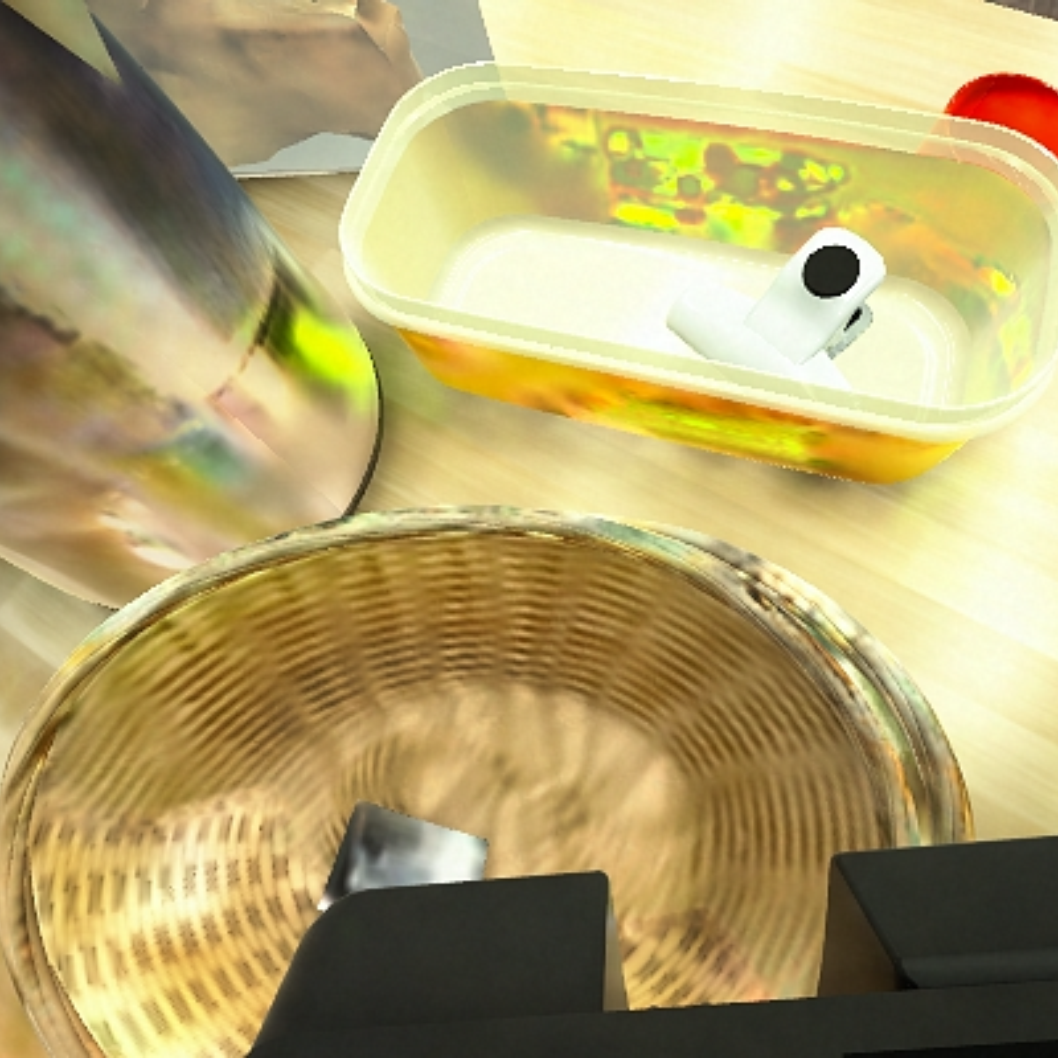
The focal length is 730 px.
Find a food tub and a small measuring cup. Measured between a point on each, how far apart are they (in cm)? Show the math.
Food tub: pixel (445, 223), depth ≈ 31.1 cm
Small measuring cup: pixel (1043, 125), depth ≈ 28.8 cm
Difference across the image ≈ 24.1 cm
Depth difference = 31.1 - 28.8 = 2.3 cm
Total distance = √(difference across the image² + depth difference²) = √(24.1² + 2.3²) = 24.2 cm
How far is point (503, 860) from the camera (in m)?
0.203
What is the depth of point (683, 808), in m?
0.205
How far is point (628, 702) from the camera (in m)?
0.210
